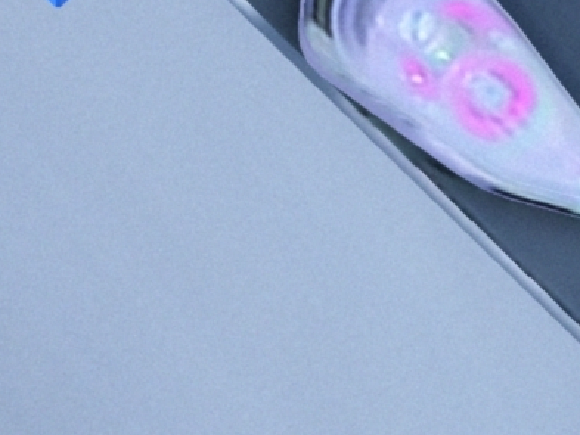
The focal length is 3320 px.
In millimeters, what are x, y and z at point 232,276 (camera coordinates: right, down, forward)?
(-20, 21, 1172)

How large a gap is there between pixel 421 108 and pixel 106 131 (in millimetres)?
339

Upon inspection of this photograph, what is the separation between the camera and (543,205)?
84.8 centimetres

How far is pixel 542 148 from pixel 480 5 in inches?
1.61

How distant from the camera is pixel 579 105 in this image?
0.862 metres

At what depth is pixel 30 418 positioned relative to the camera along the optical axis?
172.6 centimetres

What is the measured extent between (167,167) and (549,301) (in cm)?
30.7

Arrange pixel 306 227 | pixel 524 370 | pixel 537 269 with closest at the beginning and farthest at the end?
pixel 537 269 → pixel 524 370 → pixel 306 227

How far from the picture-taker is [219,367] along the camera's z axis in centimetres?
129.4

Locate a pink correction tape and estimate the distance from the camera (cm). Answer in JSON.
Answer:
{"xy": [462, 99], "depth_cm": 84.3}

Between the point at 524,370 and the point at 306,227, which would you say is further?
the point at 306,227

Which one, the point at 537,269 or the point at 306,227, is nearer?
the point at 537,269

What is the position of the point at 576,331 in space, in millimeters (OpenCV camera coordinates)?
(74, 29, 852)

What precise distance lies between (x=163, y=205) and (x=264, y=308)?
52 millimetres

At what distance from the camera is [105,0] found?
1.047 metres

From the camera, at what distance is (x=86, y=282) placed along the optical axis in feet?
4.510

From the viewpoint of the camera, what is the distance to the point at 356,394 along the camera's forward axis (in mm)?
1154

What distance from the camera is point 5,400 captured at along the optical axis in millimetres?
1748
